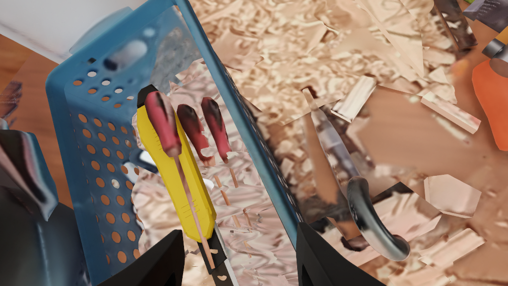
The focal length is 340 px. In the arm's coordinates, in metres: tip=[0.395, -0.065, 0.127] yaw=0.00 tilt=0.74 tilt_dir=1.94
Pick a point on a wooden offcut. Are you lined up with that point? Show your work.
Wooden offcut: pixel (439, 254)
Spot straight below the gripper: (297, 234)
Error right in the picture ≈ 0.091 m
Error up in the picture ≈ -0.015 m
Picture right, in the arm's axes = (cos(yaw), sin(yaw)) = (cos(0.00), sin(0.00)) = (1.000, 0.000)
Picture up, in the arm's axes = (-sin(yaw), cos(yaw)) = (0.000, 1.000)
Move = error right * picture right + error up * picture up = 0.091 * (1.000, 0.000) + (-0.015) * (0.000, 1.000) = (0.091, -0.015) m
Goal = tip + move = (0.395, -0.065) + (0.091, -0.015) = (0.486, -0.080) m
Distance to move = sqrt(0.091^2 + (-0.015)^2) = 0.092 m
Lined up (within 0.02 m)? 0.092 >= 0.02, so no
